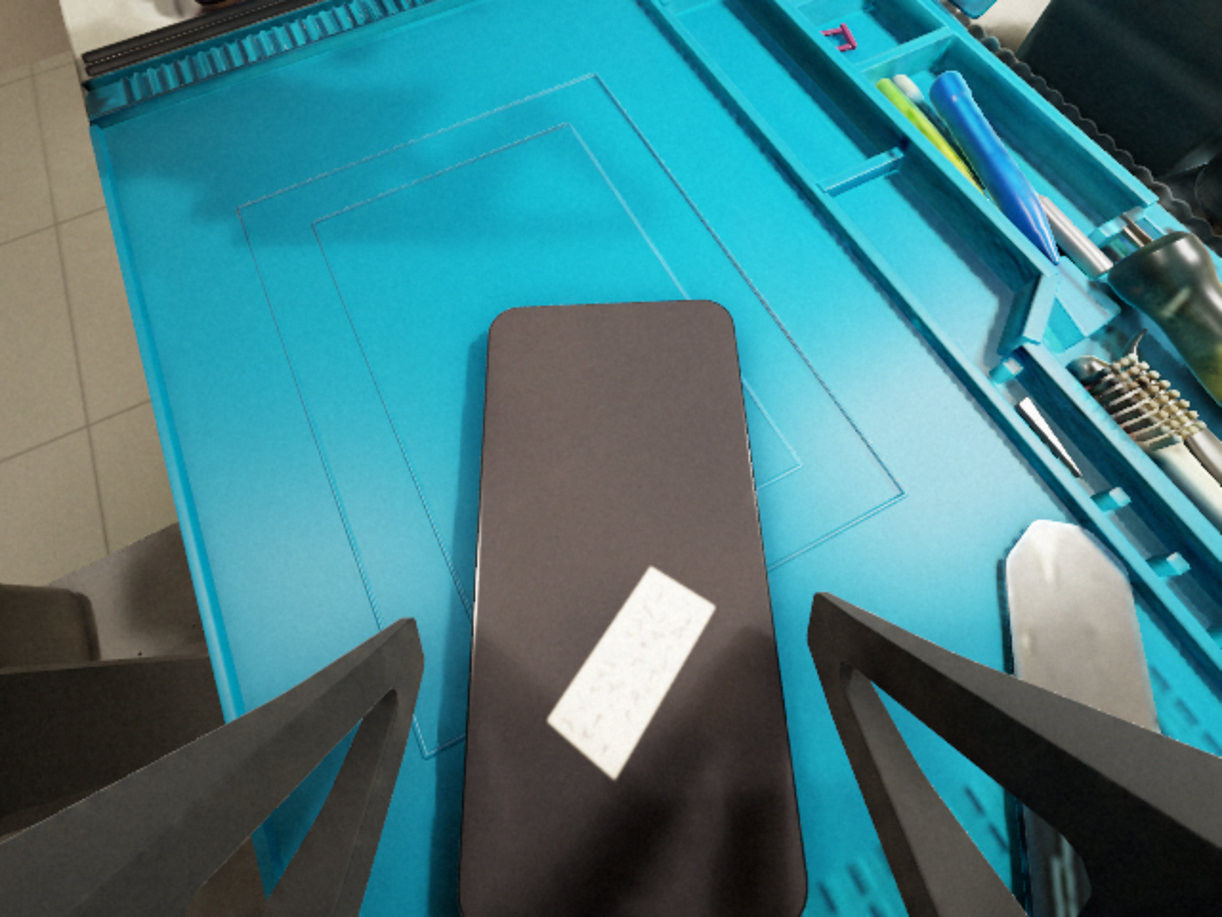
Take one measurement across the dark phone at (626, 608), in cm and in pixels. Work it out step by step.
Real size ≈ 7.5 cm
Edges: (472, 608), (773, 608)
Size in the image = 773 − 472 = 301 px
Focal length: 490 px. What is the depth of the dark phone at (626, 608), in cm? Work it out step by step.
Depth = focal length × real size ÷ size in the image = 490 × 7.5 ÷ 301 = 12.2 cm
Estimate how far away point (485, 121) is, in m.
0.19
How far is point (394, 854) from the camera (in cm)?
11.4
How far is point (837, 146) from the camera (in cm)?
18.2
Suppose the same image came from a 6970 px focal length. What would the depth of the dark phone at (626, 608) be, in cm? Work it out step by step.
Depth = focal length × real size ÷ size in the image = 6970 × 7.5 ÷ 301 = 173.7 cm
